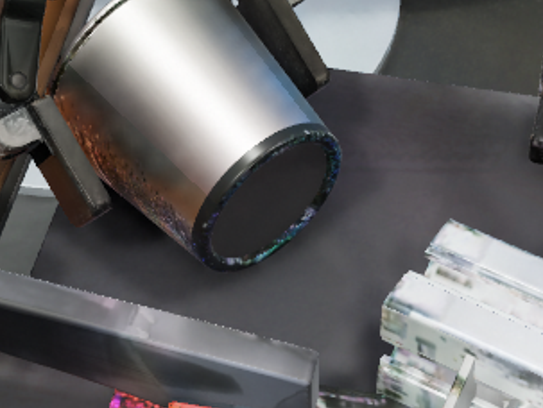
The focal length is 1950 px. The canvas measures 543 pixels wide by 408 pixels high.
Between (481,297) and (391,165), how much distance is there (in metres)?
0.10

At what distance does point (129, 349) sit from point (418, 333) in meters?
0.08

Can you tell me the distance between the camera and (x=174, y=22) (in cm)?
57.1

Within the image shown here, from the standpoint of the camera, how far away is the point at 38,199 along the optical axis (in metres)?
1.70

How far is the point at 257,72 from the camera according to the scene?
568 mm

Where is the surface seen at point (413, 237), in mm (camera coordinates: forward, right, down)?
(601, 44, 10)

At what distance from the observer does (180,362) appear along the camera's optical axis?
523 millimetres

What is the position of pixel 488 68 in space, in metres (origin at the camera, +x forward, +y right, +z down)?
(1.832, 0.203, -0.127)

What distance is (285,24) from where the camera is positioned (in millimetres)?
595

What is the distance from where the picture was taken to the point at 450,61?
1.84m

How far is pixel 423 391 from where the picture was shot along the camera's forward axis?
533 mm

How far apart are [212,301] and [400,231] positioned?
6.5 cm

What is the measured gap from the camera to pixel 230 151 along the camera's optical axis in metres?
0.55
